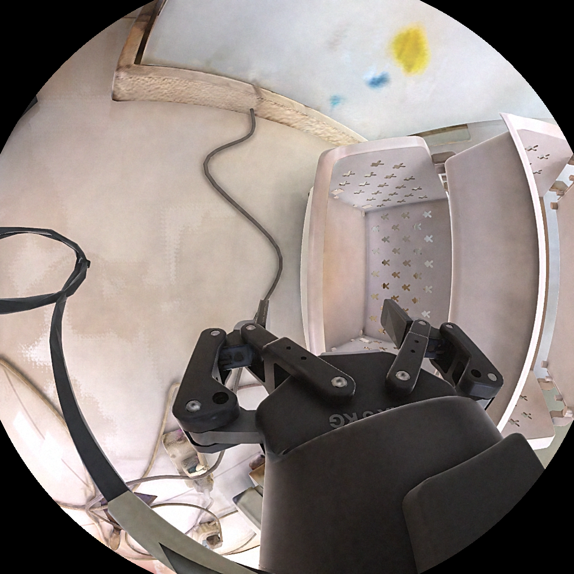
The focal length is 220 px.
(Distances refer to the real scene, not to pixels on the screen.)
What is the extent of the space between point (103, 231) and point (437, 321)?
549 mm

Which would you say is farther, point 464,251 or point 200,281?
point 200,281

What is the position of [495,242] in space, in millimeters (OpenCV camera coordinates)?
(174, -37, 120)

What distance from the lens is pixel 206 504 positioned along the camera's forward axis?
0.789ft

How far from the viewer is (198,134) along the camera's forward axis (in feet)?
0.714

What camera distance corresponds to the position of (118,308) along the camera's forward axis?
181 mm

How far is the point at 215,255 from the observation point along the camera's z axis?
0.256 metres

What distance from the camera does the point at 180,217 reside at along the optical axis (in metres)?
0.221

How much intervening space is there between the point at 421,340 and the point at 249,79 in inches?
13.67

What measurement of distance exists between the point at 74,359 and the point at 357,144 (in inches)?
16.34

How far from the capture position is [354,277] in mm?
444

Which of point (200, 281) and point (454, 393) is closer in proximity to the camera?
point (454, 393)

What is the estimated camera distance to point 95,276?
16.1cm

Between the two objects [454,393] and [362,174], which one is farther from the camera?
[362,174]

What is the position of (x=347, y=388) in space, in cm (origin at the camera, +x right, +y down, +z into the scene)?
(2.1, 3.4, 6.6)

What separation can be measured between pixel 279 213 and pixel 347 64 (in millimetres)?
254

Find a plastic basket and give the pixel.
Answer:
[327, 292]

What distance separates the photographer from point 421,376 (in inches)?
2.94
